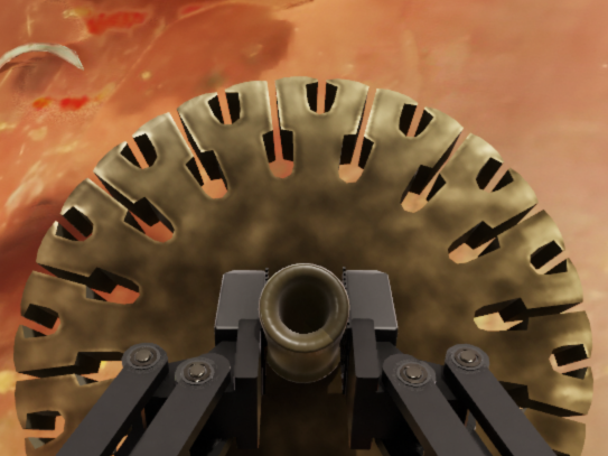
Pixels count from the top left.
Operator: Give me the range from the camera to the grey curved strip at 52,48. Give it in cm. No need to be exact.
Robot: 44 cm
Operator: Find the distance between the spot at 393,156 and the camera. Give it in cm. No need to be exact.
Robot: 19 cm
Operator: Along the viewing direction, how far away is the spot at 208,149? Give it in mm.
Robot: 190 mm
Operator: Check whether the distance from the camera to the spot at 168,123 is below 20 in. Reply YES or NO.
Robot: YES
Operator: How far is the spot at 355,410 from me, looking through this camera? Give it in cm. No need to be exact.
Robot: 13 cm
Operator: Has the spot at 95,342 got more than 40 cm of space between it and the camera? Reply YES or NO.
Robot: NO
